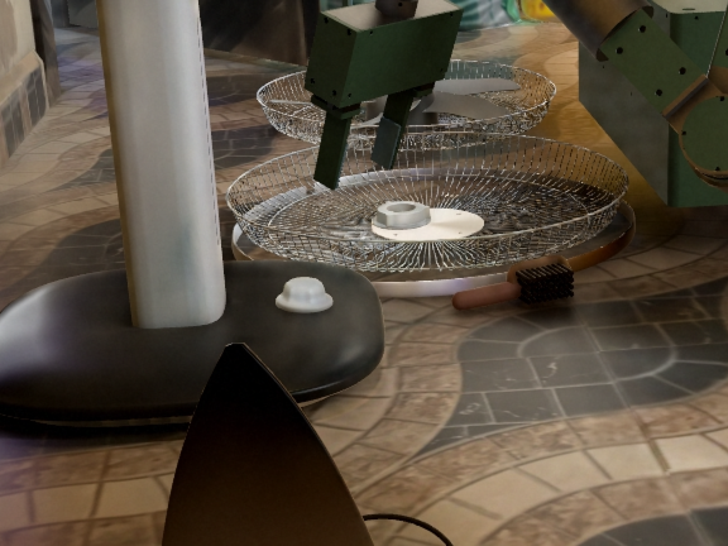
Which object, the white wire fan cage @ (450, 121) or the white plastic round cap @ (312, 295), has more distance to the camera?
the white wire fan cage
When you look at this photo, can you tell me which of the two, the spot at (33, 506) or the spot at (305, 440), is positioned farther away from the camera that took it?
the spot at (33, 506)
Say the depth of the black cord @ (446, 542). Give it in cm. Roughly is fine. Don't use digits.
ninety centimetres
